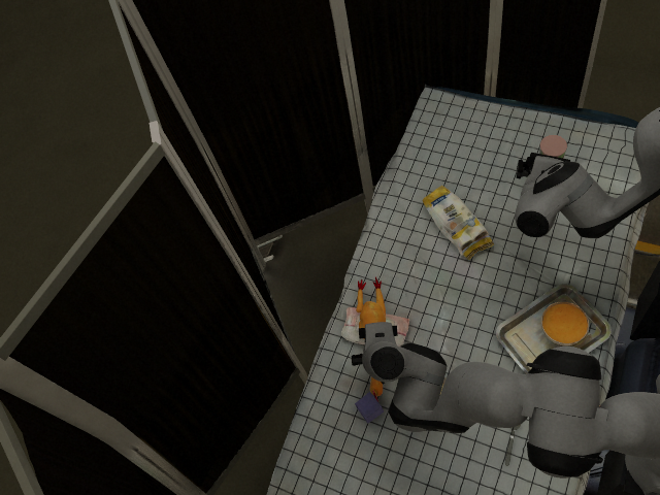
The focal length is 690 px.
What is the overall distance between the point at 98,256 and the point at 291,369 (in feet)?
4.000

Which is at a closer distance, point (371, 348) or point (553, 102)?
point (371, 348)

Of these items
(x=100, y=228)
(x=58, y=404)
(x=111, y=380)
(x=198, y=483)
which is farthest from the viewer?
(x=198, y=483)

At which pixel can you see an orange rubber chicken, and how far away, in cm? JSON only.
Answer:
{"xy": [375, 312], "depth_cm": 177.2}

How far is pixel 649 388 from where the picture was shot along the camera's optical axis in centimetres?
181.5

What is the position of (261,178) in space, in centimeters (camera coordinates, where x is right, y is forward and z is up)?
(-23.4, 234.5, 23.4)

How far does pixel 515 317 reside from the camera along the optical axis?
5.851ft

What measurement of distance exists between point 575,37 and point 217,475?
6.062 ft

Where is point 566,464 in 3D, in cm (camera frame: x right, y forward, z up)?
(38.7, 112.1, -35.4)

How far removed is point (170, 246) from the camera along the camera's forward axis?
1.407 m

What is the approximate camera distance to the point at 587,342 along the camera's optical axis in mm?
1737

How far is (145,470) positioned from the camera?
172.6 cm

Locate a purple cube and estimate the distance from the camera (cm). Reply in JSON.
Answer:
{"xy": [367, 406], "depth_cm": 170.6}

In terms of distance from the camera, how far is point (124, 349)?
1.408 m

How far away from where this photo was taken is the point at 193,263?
150.8cm

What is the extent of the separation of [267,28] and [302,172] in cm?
67.7

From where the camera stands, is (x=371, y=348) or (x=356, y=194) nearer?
(x=371, y=348)

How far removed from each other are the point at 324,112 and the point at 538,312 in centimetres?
90.0

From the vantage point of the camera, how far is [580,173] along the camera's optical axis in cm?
143.9
